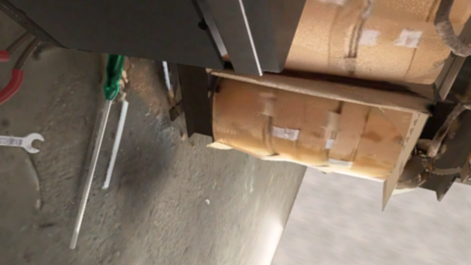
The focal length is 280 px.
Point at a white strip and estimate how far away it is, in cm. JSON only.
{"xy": [123, 111], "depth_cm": 64.1}
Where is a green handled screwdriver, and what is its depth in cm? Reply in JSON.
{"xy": [110, 81], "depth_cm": 56.1}
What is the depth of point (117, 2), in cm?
12.9
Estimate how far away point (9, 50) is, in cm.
39.8
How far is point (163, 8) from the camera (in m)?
0.122
